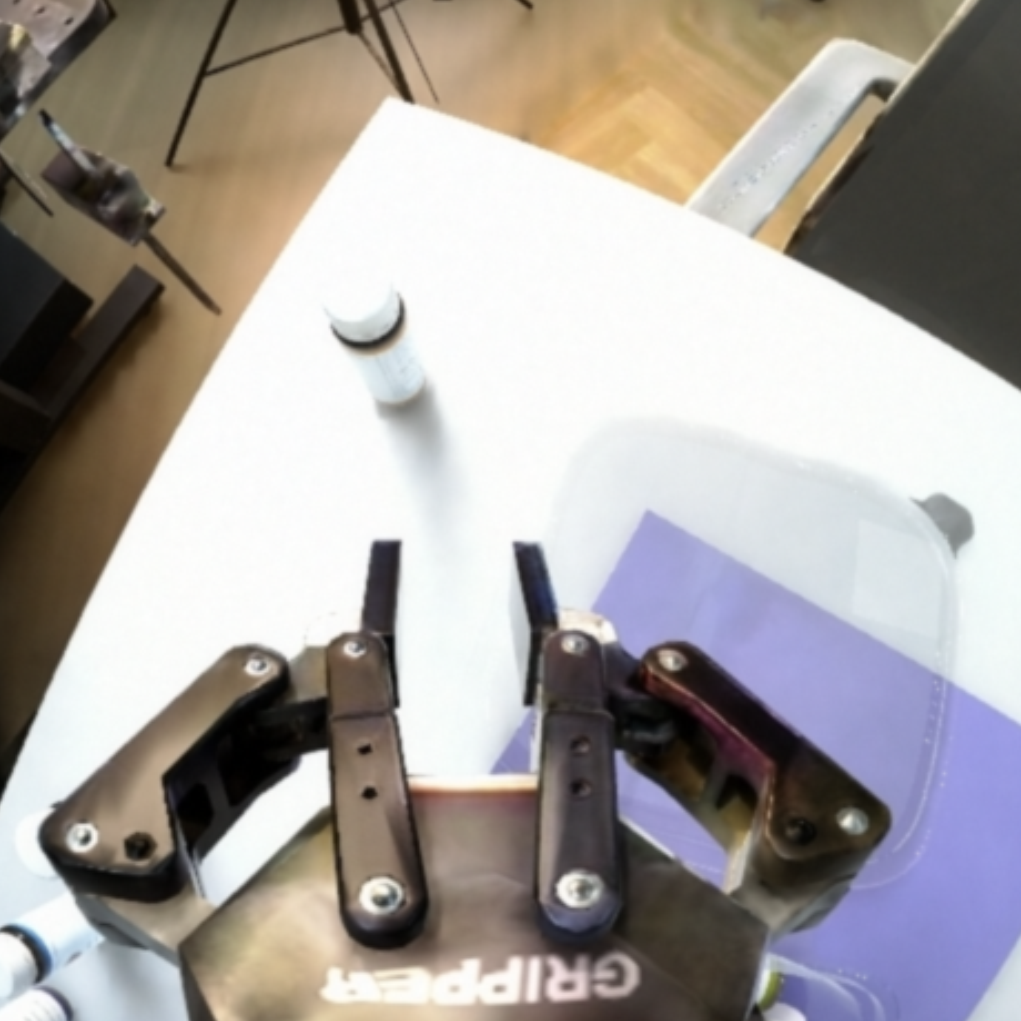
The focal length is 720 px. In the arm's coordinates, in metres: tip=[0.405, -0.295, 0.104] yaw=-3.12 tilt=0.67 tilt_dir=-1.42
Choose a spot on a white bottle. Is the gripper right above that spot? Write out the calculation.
White bottle: pixel (400, 356)
Going straight down, the gripper lands at: (471, 585)
Offset right in the image ~ -0.020 m
Offset up in the image ~ 0.069 m
Image right, in the arm's axes = (cos(yaw), sin(yaw)) = (cos(-3.12), sin(-3.12)) = (-1.000, -0.022)
Image up, in the arm's axes = (-sin(yaw), cos(yaw)) = (0.022, -1.000)
Move = offset right * image right + offset up * image up = -0.020 * (-1.000, -0.022) + 0.069 * (0.022, -1.000) = (0.022, -0.069) m
Target = tip + move = (0.405, -0.295) + (0.022, -0.069) = (0.427, -0.364) m
Length of the move = sqrt(0.022**2 + (-0.069)**2) = 0.072 m
Lined up (within 0.02 m)? 0.072 >= 0.02, so no
